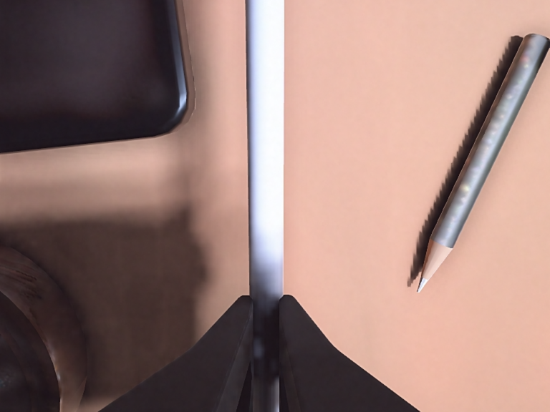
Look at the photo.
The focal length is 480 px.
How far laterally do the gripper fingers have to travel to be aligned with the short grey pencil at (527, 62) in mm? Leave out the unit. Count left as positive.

-71

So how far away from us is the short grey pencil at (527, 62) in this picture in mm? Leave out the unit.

133

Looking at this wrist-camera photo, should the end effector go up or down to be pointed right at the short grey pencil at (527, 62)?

up

